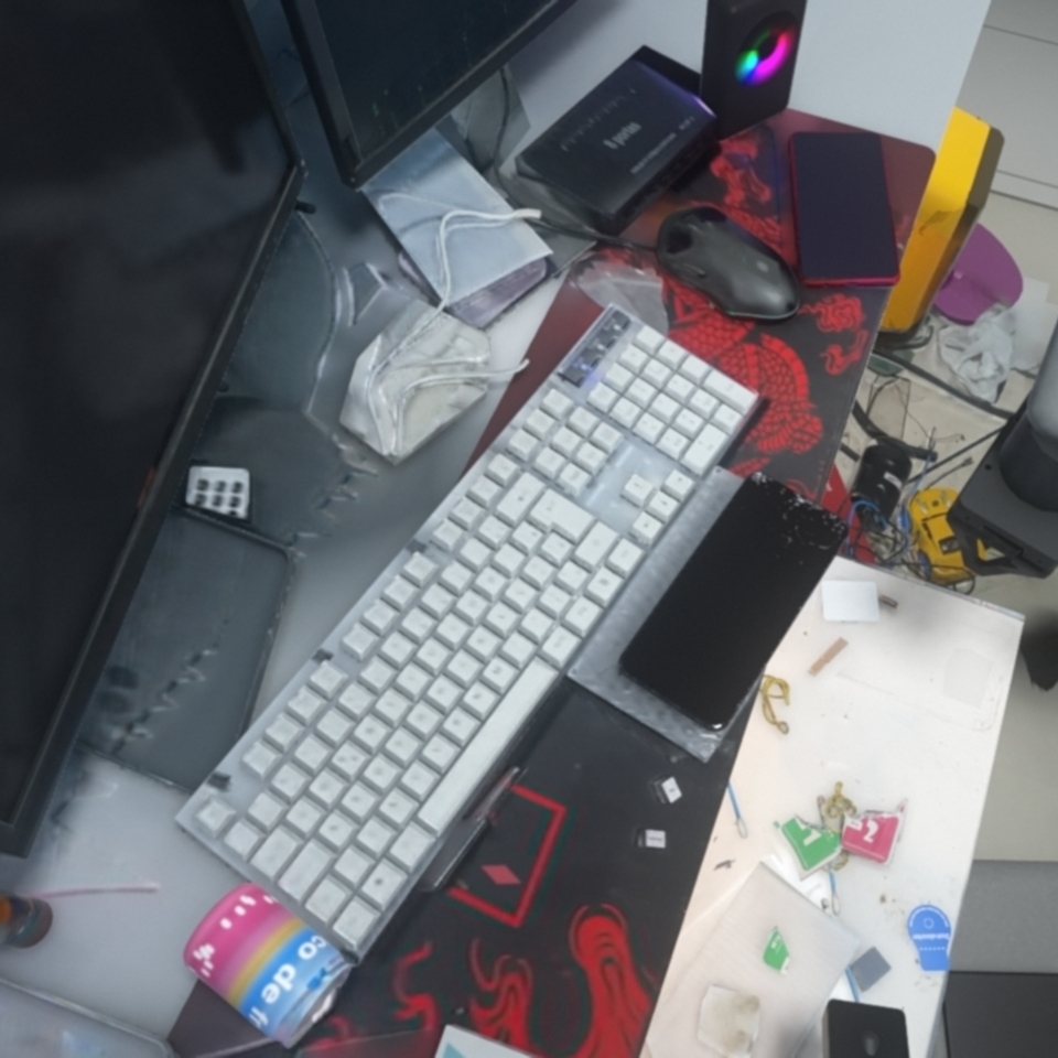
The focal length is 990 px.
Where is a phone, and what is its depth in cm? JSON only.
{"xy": [830, 219], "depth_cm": 76.2}
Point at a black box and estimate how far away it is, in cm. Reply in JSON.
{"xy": [606, 175], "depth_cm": 75.3}
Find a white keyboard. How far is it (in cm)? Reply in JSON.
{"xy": [488, 618], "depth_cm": 60.4}
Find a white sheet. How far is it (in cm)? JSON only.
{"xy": [798, 918], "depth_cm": 68.0}
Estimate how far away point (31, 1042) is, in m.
0.503
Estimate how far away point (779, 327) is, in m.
0.725
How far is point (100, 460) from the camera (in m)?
0.511
